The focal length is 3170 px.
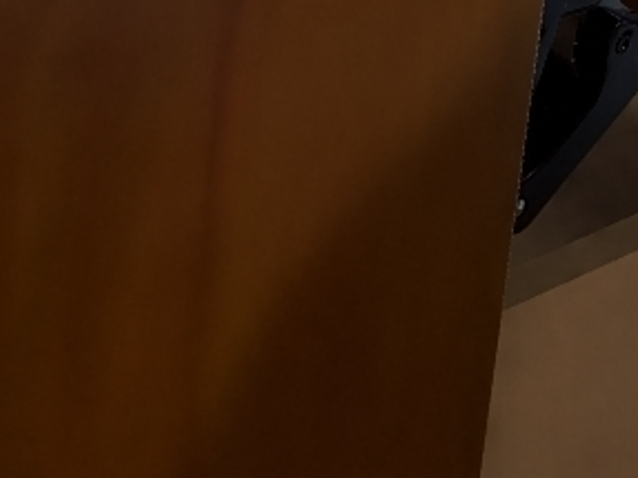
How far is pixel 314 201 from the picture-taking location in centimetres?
54.0

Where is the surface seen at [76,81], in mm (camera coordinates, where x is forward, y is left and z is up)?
(487, 37, 24)

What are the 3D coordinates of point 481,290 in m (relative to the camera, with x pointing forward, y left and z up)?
(0.585, -0.030, -0.009)

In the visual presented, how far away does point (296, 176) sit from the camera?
53.4 centimetres

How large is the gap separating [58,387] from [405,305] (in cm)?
8.0

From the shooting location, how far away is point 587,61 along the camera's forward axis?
71.8 cm

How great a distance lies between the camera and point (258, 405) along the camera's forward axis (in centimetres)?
55.6

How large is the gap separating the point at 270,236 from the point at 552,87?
214mm

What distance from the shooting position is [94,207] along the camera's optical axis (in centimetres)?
50.3

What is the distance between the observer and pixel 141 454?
0.540 meters

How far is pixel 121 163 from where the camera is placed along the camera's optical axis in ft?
1.649

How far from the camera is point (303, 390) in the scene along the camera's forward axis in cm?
56.3

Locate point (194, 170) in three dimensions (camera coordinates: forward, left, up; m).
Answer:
(0.515, 0.020, 0.011)

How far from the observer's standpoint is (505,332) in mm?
630
